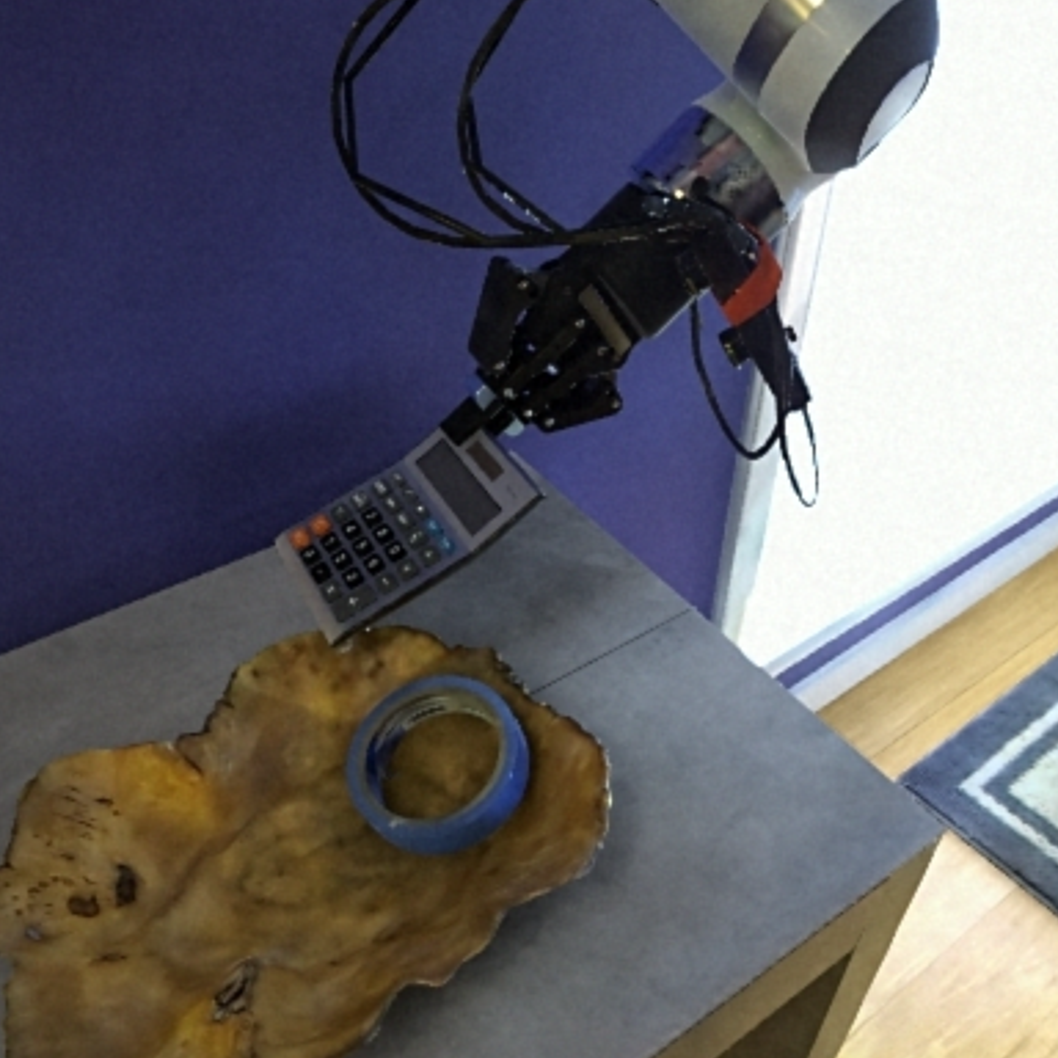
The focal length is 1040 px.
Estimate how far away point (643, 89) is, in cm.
75.4
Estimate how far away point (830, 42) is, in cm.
47.6
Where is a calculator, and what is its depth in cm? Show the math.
Location: (433, 489)
Endpoints: (303, 597), (511, 456)
Size in pixels = sqrt((511 - 303)^2 + (597 - 456)^2) = 251 px
Physical size: about 14.3 cm
Depth = focal length * physical size / size in pixels = 1040 * 14.3 / 251 = 59.3 cm
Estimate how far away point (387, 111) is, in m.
0.640
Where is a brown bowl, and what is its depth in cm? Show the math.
Location: (119, 896)
Endpoints: (8, 1012), (571, 716)
Size in pixels = sqrt((571 - 8)^2 + (1012 - 716)^2) = 636 px
Physical size: about 29.5 cm
Depth = focal length * physical size / size in pixels = 1040 * 29.5 / 636 = 48.2 cm
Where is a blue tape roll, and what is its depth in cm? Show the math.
Location: (480, 814)
Endpoints: (375, 828), (504, 699)
Size in pixels = sqrt((504 - 375)^2 + (828 - 699)^2) = 182 px
Physical size: about 9.5 cm
Depth = focal length * physical size / size in pixels = 1040 * 9.5 / 182 = 54.3 cm
